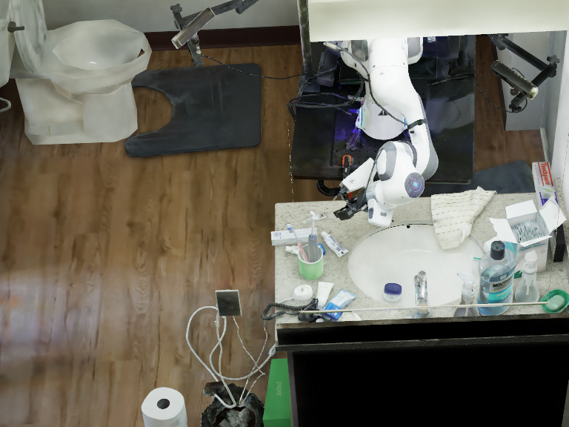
the black coiled cord at (297, 308) depth (from camera): 14.4 ft
point-to-point distance the toilet mat at (206, 105)–the point at (115, 365): 4.5 ft
est. distance the patterned cloth at (447, 219) to the black coiled cord at (297, 308): 1.9 ft
the point at (100, 253) → the point at (20, 275) length: 1.0 ft
measured depth of the patterned cloth at (447, 219): 15.1 ft
